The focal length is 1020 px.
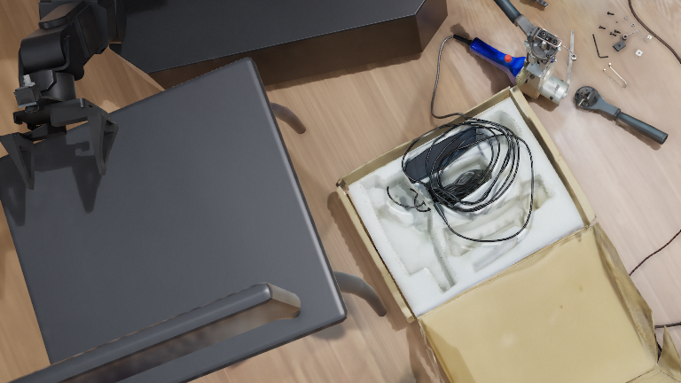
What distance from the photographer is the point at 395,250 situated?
6.246 ft

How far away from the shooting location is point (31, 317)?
6.590ft

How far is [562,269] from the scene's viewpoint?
5.929 ft

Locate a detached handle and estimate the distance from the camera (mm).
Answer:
[593,96], 1904 mm

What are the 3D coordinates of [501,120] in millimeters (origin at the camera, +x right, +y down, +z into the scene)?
(303, -134, 1912)

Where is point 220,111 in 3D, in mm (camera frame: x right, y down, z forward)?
(-181, -121, 1532)

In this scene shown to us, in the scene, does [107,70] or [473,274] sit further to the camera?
[107,70]

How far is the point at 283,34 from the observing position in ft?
5.811

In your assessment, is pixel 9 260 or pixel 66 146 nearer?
pixel 66 146

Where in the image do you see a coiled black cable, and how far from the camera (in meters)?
(503, 132), 1.843 meters

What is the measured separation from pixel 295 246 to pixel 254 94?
0.789ft

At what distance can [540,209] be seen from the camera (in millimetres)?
1824

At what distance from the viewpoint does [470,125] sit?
1.853 meters

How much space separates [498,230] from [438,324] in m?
0.213

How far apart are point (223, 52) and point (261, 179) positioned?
0.367 meters

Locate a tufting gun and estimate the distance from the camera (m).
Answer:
(526,74), 1.831 m

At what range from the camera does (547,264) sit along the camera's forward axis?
1.808m

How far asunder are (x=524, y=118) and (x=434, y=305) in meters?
0.382

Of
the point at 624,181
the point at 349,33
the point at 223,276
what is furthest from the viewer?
the point at 624,181

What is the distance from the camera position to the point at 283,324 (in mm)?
1463
